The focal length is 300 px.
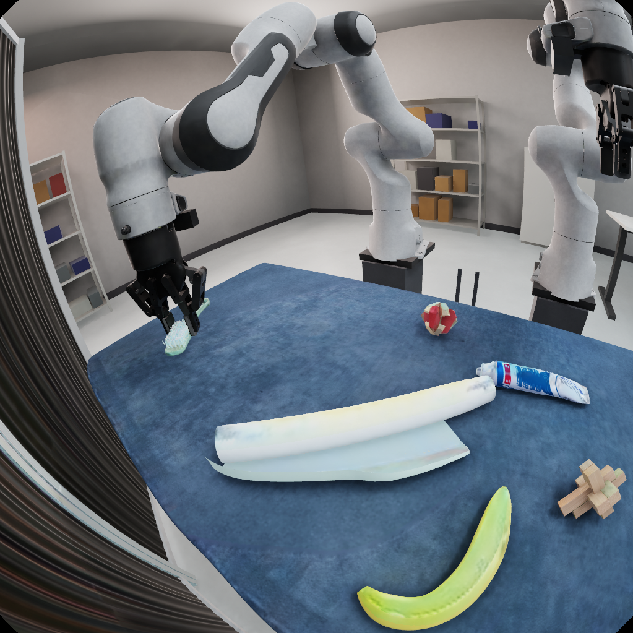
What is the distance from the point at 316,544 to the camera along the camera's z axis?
236 mm

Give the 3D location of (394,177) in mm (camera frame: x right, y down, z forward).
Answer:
(203, -362, 708)

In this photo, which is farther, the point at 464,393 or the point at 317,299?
the point at 317,299

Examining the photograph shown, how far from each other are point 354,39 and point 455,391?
0.603 meters

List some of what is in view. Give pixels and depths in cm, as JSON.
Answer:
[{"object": "wooden burr puzzle", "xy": [601, 499], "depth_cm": 15.4}, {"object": "yellow banana", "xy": [486, 563], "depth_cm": 16.2}, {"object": "green brush", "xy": [176, 346], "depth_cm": 39.8}, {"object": "white paper roll", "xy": [364, 435], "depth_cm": 32.5}]

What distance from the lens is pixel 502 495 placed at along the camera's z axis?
218 mm

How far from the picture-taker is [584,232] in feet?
1.458

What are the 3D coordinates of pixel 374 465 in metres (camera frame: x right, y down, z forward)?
(0.065, 0.167, 0.305)

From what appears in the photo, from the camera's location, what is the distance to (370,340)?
0.525 meters

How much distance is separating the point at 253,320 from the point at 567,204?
74.0 cm

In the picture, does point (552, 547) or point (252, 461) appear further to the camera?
point (252, 461)

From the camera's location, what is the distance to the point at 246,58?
10.66 inches

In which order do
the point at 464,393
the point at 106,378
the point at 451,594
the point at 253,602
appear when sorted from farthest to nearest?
1. the point at 106,378
2. the point at 464,393
3. the point at 253,602
4. the point at 451,594

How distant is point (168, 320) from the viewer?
0.420 meters

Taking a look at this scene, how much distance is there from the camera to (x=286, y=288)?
2.490 feet

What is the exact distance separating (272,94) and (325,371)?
410 mm

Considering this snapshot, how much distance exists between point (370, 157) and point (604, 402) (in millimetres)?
747

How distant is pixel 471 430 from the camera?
0.327 meters
